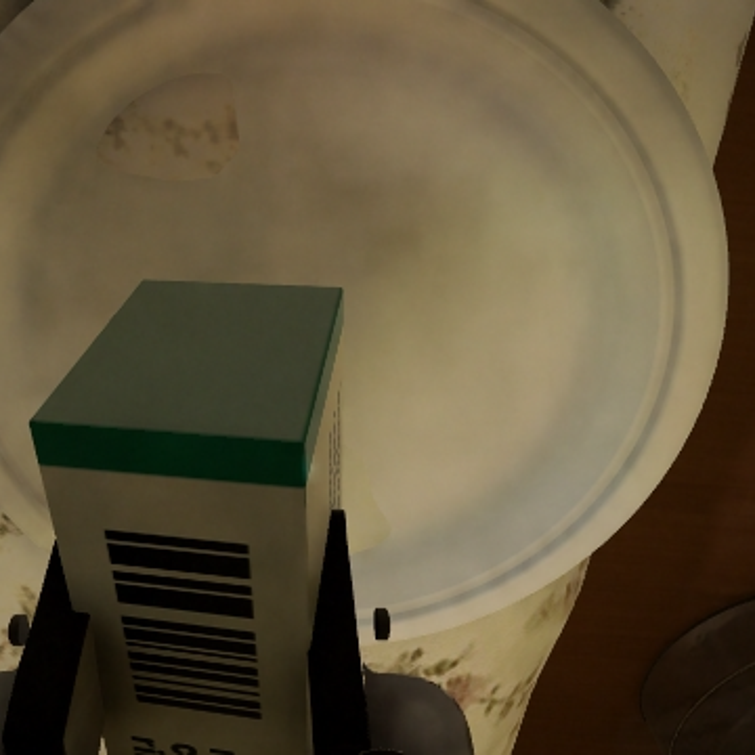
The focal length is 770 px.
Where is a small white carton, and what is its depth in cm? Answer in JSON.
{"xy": [147, 426], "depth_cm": 8.5}
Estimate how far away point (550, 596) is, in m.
0.343
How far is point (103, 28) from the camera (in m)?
0.202
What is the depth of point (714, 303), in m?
0.224
